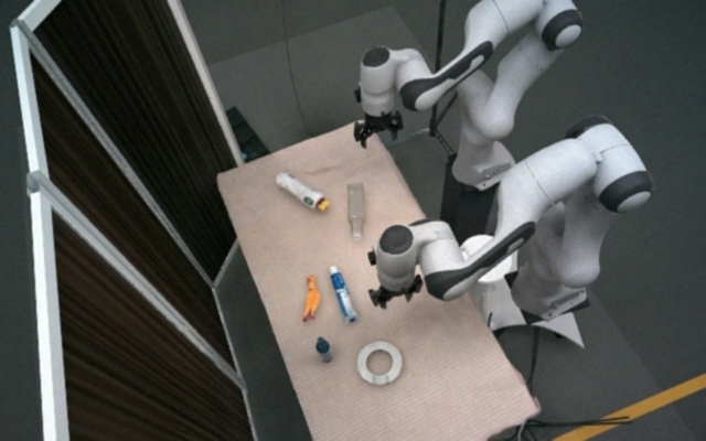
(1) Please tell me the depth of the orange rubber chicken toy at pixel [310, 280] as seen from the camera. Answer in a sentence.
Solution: Measured from the camera, the orange rubber chicken toy at pixel [310, 280] is 5.7 feet away.
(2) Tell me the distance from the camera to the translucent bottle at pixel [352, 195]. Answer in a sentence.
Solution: The camera depth at the translucent bottle at pixel [352, 195] is 6.1 feet.
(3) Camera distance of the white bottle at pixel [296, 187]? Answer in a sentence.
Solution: In this image, the depth of the white bottle at pixel [296, 187] is roughly 6.2 feet.
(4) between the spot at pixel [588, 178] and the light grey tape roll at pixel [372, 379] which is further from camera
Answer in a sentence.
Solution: Measured from the camera, the farther of the spot at pixel [588, 178] and the light grey tape roll at pixel [372, 379] is the light grey tape roll at pixel [372, 379].
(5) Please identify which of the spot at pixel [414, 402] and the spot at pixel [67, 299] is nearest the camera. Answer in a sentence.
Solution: Between the spot at pixel [414, 402] and the spot at pixel [67, 299], the one more in the foreground is the spot at pixel [67, 299].
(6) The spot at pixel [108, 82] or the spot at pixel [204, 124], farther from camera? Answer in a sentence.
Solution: Measured from the camera, the farther of the spot at pixel [108, 82] and the spot at pixel [204, 124] is the spot at pixel [204, 124].
